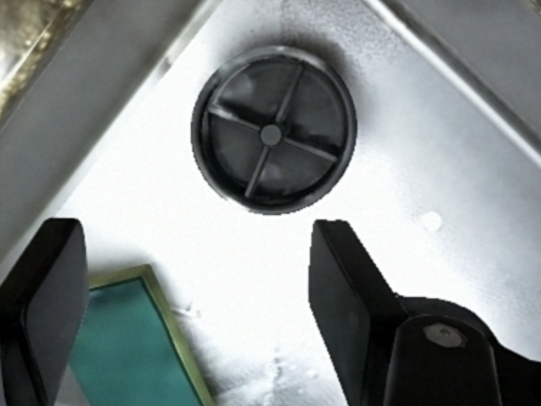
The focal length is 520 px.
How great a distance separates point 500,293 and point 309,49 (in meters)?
0.183

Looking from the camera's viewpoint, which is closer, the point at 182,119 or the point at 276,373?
the point at 182,119

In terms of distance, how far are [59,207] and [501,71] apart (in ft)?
0.831

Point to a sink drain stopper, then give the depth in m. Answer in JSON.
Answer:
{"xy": [266, 115], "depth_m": 0.285}

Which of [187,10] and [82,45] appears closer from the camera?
[82,45]

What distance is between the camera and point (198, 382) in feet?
1.113

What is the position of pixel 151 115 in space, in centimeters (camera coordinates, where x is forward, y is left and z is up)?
(29.6, 7.0, 5.1)

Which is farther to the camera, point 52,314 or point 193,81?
point 193,81

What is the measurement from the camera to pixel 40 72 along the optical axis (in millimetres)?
153

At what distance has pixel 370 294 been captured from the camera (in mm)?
86

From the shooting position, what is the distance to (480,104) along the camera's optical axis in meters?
0.289

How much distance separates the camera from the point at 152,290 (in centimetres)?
31.3

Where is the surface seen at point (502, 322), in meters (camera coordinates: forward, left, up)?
(0.332, -0.138, -0.072)

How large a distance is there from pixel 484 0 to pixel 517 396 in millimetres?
150

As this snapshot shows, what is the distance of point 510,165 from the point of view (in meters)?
0.299

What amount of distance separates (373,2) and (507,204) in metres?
0.134

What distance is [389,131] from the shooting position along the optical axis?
0.296 metres

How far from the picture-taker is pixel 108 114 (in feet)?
0.936
